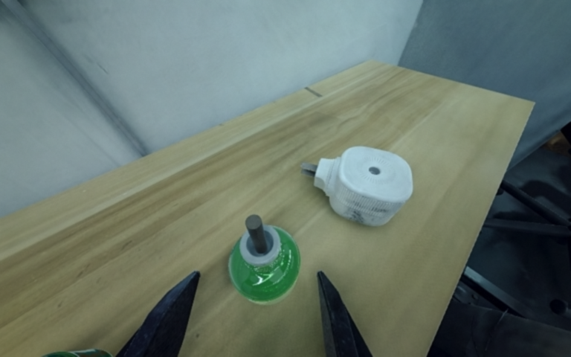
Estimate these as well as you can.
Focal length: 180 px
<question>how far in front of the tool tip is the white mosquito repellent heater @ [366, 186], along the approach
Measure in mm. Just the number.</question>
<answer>44</answer>
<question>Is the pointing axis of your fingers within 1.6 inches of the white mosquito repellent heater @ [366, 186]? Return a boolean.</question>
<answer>false</answer>
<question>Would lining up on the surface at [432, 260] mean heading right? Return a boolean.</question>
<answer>true</answer>
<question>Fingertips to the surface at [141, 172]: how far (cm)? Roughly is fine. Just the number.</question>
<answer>18</answer>
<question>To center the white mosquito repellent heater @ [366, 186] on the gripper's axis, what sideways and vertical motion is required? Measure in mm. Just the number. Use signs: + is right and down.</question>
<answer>(73, -34)</answer>
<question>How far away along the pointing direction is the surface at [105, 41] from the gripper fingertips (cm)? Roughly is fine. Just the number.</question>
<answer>13</answer>
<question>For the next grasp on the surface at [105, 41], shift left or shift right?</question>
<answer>left</answer>
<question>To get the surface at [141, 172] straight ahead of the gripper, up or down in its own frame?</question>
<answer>up</answer>
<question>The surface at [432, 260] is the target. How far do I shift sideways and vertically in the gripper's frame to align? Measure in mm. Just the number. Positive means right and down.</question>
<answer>(126, 19)</answer>
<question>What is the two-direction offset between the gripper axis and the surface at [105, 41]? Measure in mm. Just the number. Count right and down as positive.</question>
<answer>(-143, -132)</answer>
